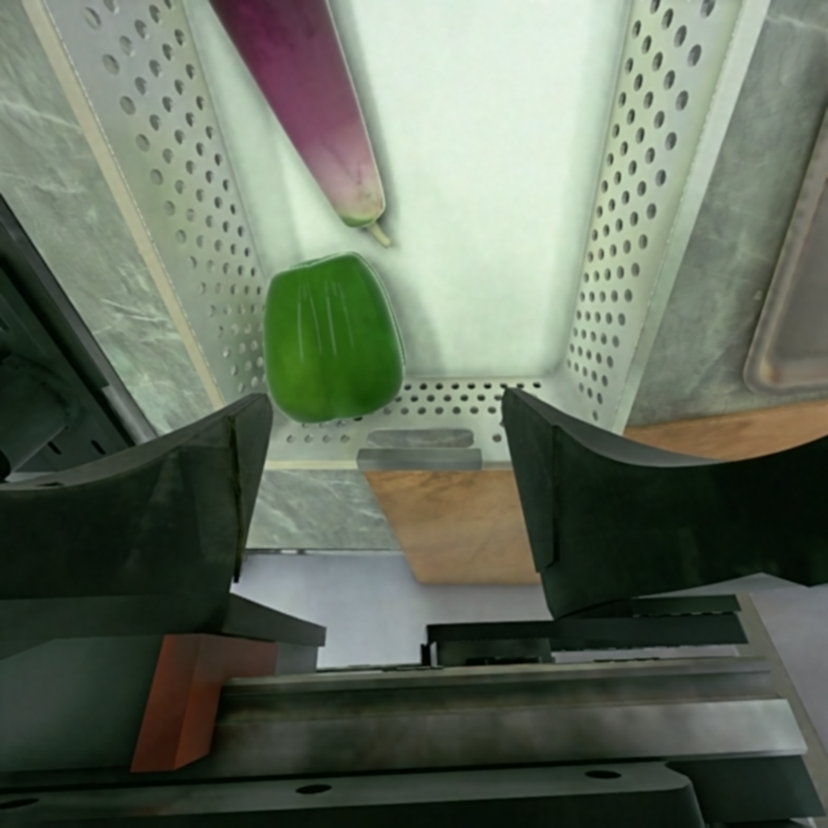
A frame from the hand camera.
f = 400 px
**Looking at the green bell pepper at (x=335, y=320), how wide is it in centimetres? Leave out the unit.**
7.3

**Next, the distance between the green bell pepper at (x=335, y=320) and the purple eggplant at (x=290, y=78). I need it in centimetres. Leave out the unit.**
9.5

